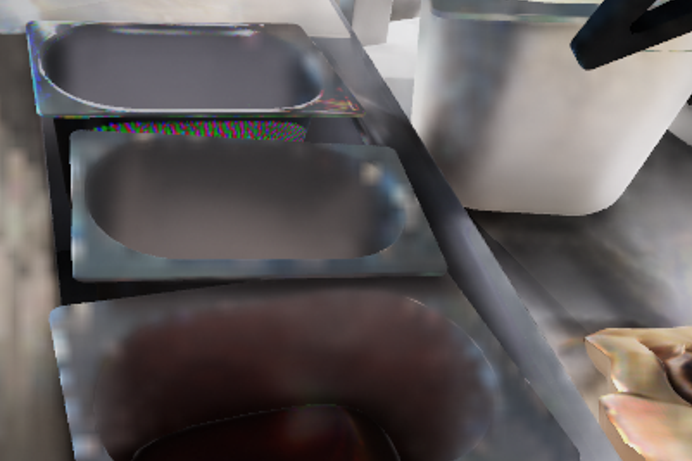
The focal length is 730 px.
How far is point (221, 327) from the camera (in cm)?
30.1
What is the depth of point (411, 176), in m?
0.383
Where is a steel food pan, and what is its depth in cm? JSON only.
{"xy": [297, 211], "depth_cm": 39.8}
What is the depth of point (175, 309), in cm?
28.8
